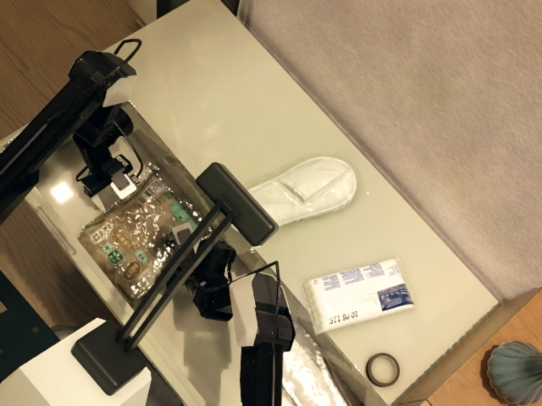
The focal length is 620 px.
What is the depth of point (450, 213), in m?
1.248
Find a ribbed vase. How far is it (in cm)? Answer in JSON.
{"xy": [517, 361], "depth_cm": 98.9}
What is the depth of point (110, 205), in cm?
143.3
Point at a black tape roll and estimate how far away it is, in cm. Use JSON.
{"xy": [395, 364], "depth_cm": 117.3}
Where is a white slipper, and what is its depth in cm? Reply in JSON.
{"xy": [311, 197], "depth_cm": 124.3}
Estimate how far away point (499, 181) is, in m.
1.073
